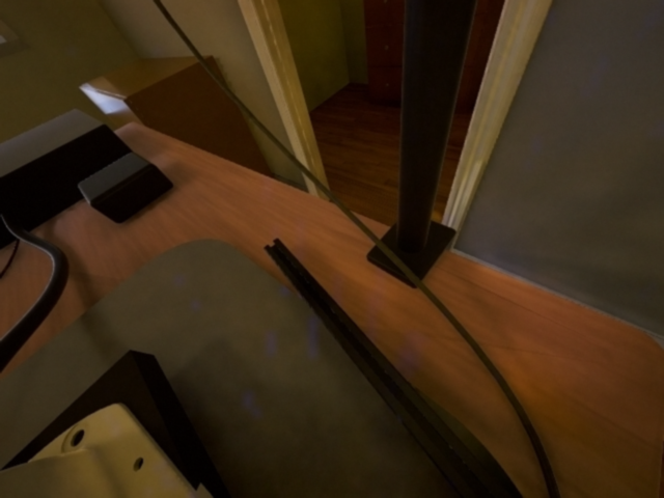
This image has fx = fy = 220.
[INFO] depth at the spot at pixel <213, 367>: 0.198 m.
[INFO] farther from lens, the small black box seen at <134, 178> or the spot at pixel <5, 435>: The small black box seen at <134, 178>.
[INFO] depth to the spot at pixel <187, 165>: 0.465 m.
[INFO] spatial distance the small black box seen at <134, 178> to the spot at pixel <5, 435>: 0.337 m.
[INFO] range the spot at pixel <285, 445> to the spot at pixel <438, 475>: 0.100 m.
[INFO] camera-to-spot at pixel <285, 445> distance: 0.155 m.
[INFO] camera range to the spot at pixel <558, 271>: 0.721 m.
